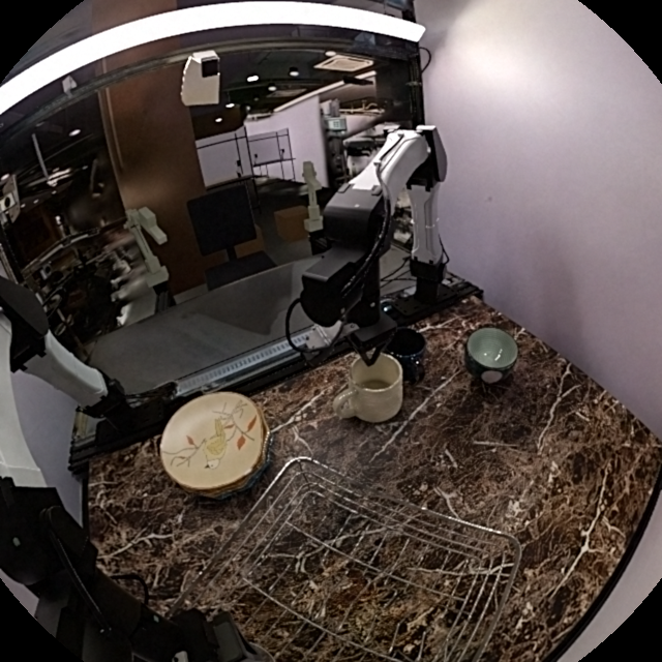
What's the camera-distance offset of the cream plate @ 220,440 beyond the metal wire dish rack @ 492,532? 208 mm
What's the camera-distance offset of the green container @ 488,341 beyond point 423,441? 102 mm
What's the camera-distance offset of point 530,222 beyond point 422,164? 124 mm
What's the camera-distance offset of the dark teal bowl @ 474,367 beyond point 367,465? 72 mm
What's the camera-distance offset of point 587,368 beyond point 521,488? 182 mm
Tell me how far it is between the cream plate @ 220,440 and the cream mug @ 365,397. 256 mm
